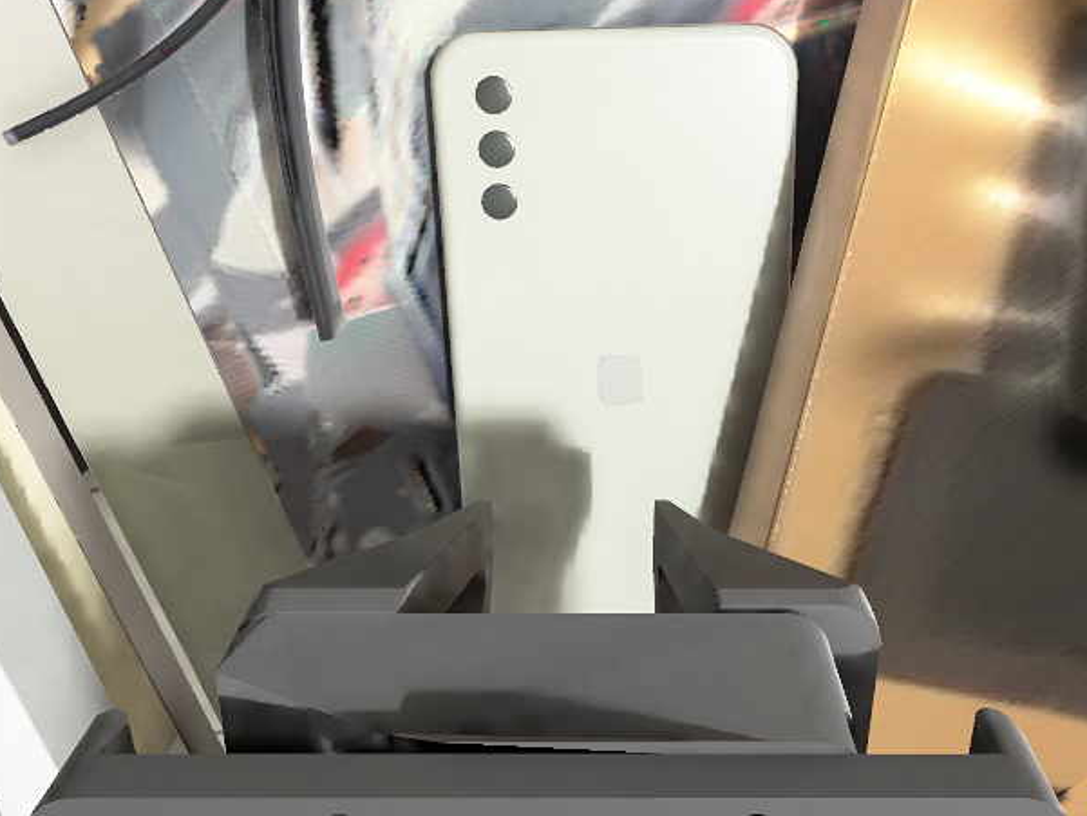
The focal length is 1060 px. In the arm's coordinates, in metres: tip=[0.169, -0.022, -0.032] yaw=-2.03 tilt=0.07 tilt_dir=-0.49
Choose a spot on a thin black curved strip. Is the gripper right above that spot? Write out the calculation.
Thin black curved strip: at (279, 26)
Where the gripper would land: (576, 448)
Gap right in the picture ≈ -0.055 m
Gap up in the picture ≈ 0.092 m
Picture right, in the arm's axes = (cos(yaw), sin(yaw)) = (cos(-2.03), sin(-2.03)) = (-0.443, -0.896)
Picture up, in the arm's axes = (-sin(yaw), cos(yaw)) = (0.896, -0.443)
Move = gap right * picture right + gap up * picture up = -0.055 * (-0.443, -0.896) + 0.092 * (0.896, -0.443) = (0.107, 0.009) m
Target = tip + move = (0.169, -0.022) + (0.107, 0.009) = (0.276, -0.013) m
Distance to move = sqrt(0.107^2 + 0.009^2) = 0.107 m
Lined up (within 0.02 m)? 0.107 >= 0.02, so no
